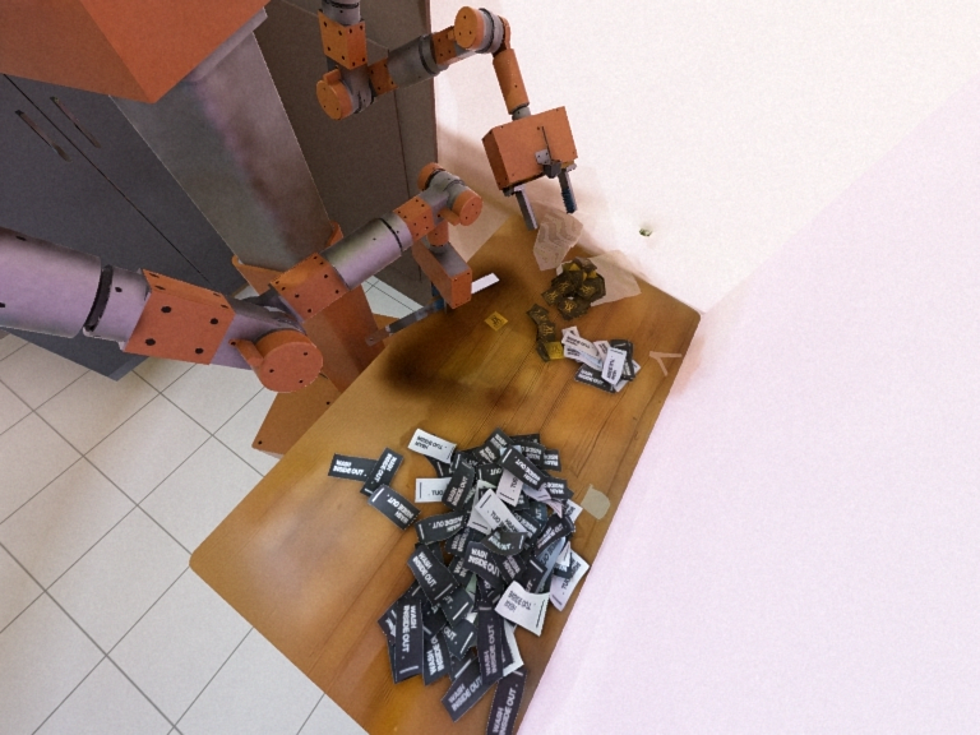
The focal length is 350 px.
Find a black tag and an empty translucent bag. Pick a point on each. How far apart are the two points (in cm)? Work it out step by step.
Black tag: at (386, 498), depth ≈ 59.6 cm
Empty translucent bag: at (556, 244), depth ≈ 85.5 cm
Gap across the image ≈ 63.2 cm
Depth gap = 85.5 − 59.6 = 25.9 cm
Total distance = √(gap across the image² + depth gap²) = √(63.2² + 25.9²) = 68.3 cm
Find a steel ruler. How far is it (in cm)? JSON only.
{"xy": [425, 313], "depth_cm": 76.8}
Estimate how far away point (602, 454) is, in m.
0.67
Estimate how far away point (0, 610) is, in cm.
105.3
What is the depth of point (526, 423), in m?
0.68
